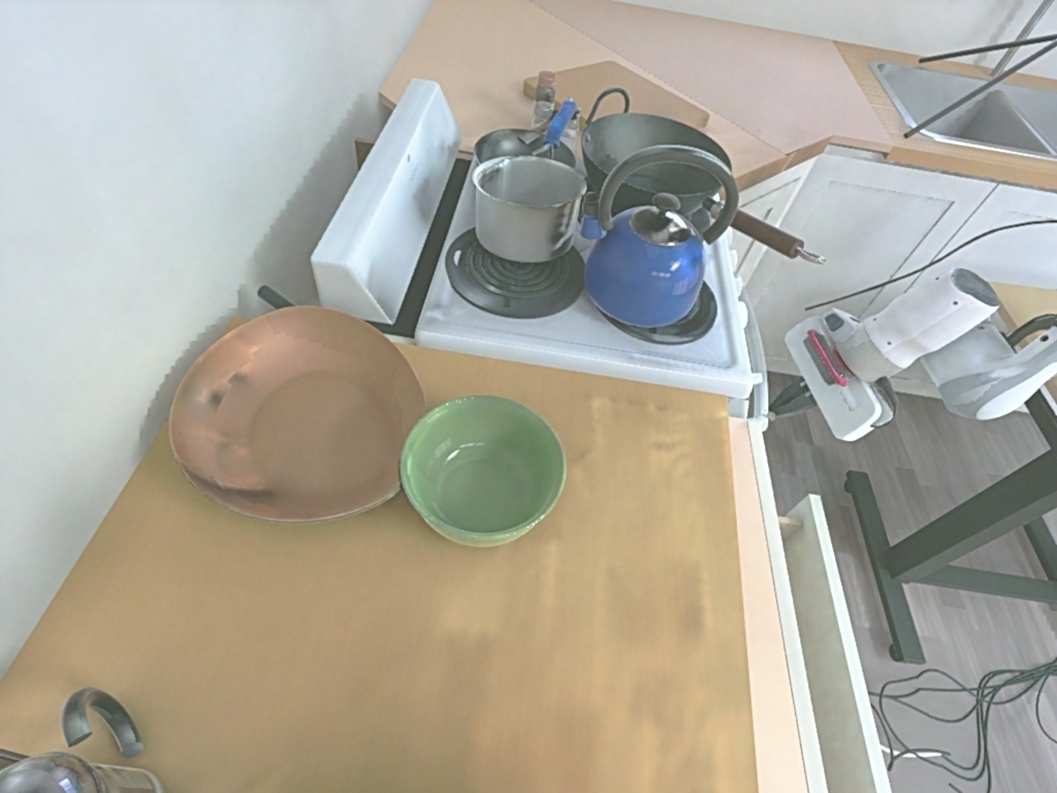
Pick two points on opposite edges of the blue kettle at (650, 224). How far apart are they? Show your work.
Actual size ≈ 21.7 cm
Edges: (609, 315), (687, 146)
Size in pixels = √((687 - 609)² + (315 - 146)²) = 186 px
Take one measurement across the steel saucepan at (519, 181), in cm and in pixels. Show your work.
Actual size ≈ 15.3 cm
Edges: (475, 184), (582, 177)
Size in pixels = √((582 - 475)² + (184 - 177)²) = 107 px
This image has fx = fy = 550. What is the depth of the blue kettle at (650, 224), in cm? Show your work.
Depth = focal length × actual size / size in pixels = 550 × 21.7 / 186 = 64.2 cm
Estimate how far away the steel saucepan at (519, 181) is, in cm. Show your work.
Depth = focal length × actual size / size in pixels = 550 × 15.3 / 107 = 78.6 cm
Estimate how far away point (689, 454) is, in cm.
66.5
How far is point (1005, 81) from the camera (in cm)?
160.5
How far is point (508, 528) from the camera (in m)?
0.572
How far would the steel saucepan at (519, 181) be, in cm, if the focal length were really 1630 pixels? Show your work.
Depth = focal length × actual size / size in pixels = 1630 × 15.3 / 107 = 233.1 cm
